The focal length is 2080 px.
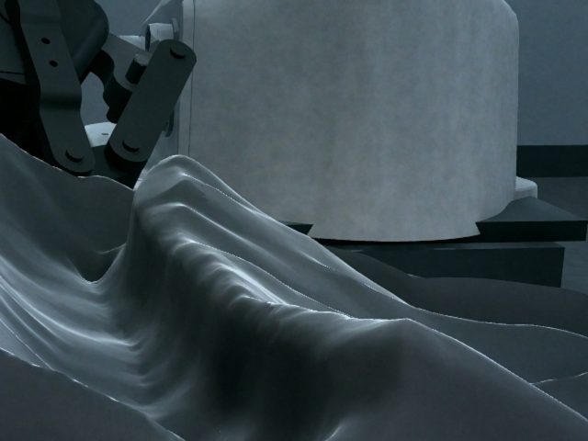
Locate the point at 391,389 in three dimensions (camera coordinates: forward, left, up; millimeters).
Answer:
(271, -13, -22)

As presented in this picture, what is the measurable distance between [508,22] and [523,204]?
0.246 feet

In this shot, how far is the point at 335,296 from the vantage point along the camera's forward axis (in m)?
0.447

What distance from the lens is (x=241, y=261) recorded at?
0.403 meters

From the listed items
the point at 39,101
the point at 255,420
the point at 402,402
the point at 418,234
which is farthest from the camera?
the point at 418,234

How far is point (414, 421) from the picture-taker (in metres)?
0.267

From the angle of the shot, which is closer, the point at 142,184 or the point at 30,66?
the point at 142,184

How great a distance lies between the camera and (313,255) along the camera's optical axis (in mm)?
470

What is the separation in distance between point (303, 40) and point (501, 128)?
102 mm

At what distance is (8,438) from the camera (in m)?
0.250

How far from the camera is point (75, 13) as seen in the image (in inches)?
23.40

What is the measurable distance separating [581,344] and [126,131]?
15.2 centimetres

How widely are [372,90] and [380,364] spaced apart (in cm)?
52.1

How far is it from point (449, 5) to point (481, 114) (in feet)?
0.164

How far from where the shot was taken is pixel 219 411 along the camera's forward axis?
351mm

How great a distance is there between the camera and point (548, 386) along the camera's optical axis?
0.434 meters

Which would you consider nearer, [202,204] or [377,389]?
[377,389]

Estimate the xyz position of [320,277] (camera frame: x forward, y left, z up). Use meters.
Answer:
(0.453, -0.006, -0.012)

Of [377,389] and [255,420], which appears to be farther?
[255,420]

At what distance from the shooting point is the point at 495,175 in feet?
2.749

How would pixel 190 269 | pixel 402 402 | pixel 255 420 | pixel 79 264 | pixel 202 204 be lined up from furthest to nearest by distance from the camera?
pixel 79 264 → pixel 202 204 → pixel 190 269 → pixel 255 420 → pixel 402 402

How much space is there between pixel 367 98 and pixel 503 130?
81 millimetres

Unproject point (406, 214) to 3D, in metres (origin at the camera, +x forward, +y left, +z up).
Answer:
(0.796, -0.043, 0.002)
